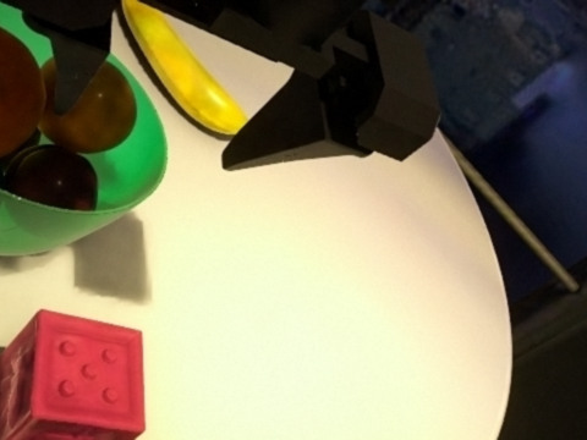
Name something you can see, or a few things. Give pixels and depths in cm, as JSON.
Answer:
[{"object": "yellow banana", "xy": [159, 36], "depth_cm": 57.9}]

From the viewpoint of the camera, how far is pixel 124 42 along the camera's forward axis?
59.5 centimetres

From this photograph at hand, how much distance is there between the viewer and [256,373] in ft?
1.530

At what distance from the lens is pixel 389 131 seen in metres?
0.291

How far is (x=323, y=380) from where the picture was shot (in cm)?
50.6

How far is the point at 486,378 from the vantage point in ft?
2.171

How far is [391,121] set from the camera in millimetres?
286

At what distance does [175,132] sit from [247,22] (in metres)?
0.341

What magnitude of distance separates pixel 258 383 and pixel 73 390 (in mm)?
172

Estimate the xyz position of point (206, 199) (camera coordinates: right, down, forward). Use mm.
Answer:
(-68, -16, 541)

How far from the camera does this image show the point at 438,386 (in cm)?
60.0

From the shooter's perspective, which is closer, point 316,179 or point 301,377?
point 301,377

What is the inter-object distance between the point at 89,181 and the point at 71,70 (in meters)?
0.137

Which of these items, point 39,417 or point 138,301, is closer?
point 39,417

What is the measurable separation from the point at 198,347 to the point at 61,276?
0.316 ft

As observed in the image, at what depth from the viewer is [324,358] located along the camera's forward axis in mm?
522

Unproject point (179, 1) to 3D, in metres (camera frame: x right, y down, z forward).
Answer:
(-0.040, -0.077, 0.246)
